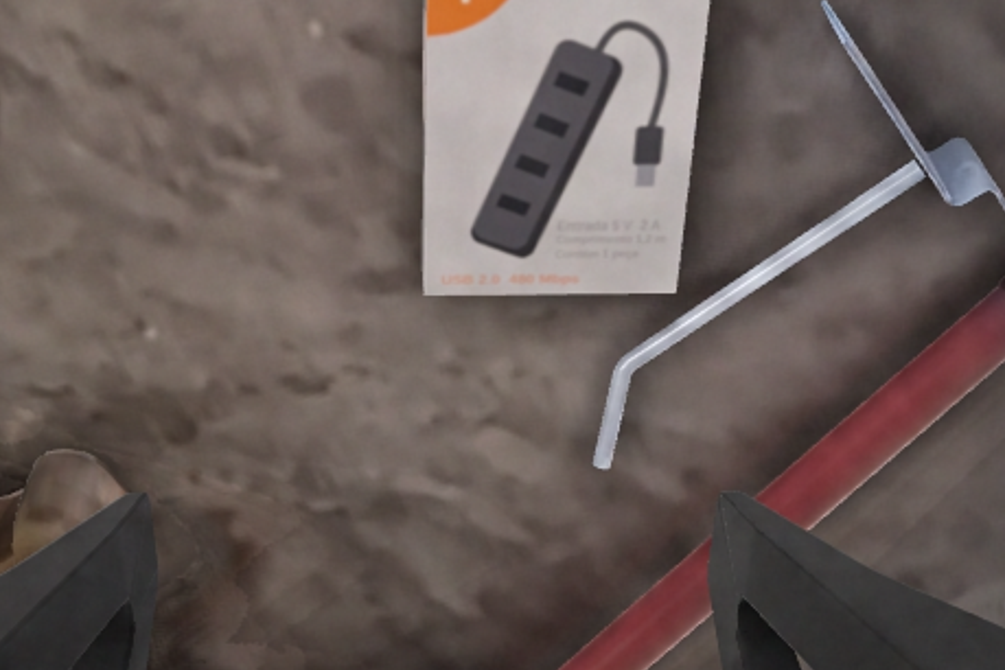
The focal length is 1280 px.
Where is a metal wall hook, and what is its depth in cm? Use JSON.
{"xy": [802, 250], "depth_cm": 29.8}
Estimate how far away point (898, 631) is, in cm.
11.2
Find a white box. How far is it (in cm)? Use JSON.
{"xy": [603, 182], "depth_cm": 28.5}
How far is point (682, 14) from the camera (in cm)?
26.7
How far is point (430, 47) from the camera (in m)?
0.269
